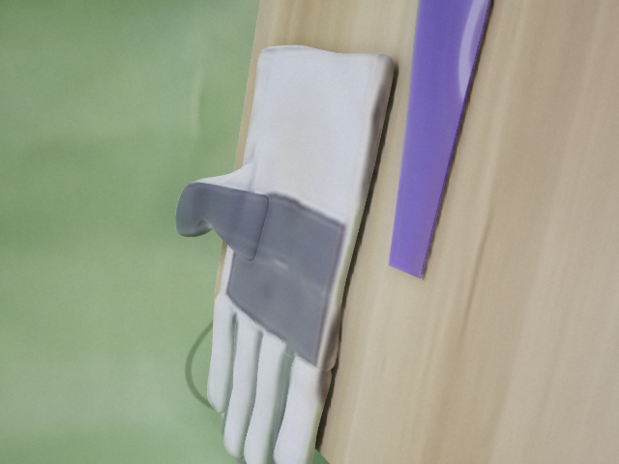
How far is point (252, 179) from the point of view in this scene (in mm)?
463

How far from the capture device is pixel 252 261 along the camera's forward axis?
1.504 ft

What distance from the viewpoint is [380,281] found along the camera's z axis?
1.203 ft

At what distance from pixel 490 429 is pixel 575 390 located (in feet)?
0.155

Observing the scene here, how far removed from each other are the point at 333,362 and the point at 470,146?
14.3 centimetres

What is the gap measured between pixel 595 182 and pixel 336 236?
14.9cm

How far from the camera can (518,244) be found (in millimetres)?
290

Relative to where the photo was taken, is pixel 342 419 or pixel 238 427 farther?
pixel 238 427

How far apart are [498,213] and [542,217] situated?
0.023 meters

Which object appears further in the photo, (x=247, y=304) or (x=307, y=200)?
(x=247, y=304)

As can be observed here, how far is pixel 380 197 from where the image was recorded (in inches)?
14.53

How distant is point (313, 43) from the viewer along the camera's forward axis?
43.0cm

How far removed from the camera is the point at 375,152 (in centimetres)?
36.8

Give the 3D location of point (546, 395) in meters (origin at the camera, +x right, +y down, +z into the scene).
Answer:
(0.088, 0.061, 0.276)

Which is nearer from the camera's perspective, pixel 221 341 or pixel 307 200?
pixel 307 200

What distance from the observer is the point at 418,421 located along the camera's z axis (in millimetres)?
338

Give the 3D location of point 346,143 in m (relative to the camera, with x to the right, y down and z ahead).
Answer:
(0.019, -0.044, 0.375)
